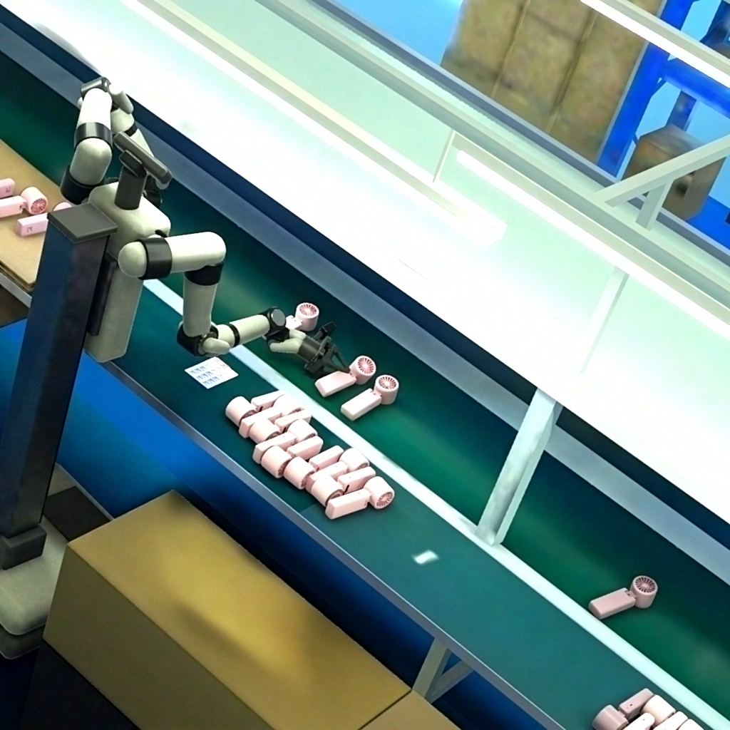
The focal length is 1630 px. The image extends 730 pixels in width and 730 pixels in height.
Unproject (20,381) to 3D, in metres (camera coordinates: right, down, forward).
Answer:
(-0.837, 0.039, 3.960)

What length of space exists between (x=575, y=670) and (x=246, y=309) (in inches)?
54.86

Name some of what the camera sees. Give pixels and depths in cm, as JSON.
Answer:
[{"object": "white belt side rail", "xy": [676, 686], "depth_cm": 370.9}, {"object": "piled fan", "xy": [328, 491], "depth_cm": 382.0}, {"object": "pink fan", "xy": [330, 385], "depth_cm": 419.7}]

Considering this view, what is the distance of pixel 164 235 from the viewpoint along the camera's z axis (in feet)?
12.453

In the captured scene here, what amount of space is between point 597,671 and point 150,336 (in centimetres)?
141.8

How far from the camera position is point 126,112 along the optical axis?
4.062 m

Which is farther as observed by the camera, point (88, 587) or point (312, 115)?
point (88, 587)

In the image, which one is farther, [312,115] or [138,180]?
[138,180]

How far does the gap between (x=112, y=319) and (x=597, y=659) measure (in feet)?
4.541

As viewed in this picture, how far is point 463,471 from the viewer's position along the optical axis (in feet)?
13.570

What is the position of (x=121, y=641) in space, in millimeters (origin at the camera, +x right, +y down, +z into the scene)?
(-553, 627, 3701)

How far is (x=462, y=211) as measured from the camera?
10.874ft

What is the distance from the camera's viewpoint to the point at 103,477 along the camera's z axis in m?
4.900

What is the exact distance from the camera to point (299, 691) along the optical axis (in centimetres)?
356.5

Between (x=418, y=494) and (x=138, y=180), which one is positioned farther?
(x=418, y=494)

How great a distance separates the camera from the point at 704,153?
136.54 inches

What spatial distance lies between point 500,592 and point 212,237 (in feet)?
3.488

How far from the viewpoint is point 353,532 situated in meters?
3.812
